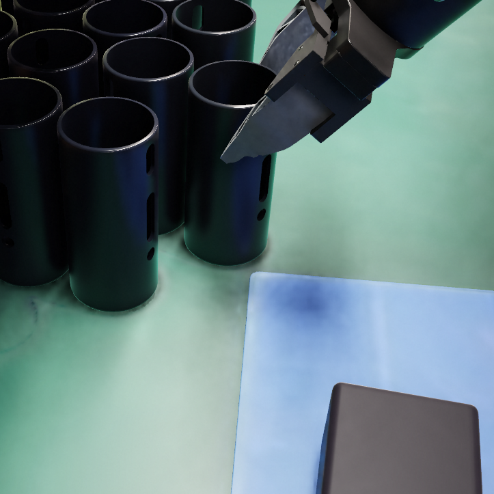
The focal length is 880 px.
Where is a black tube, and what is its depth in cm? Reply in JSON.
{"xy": [124, 203], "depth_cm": 45.4}
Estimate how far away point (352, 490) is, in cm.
35.7
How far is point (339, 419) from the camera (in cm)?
38.4
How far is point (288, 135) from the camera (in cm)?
42.7
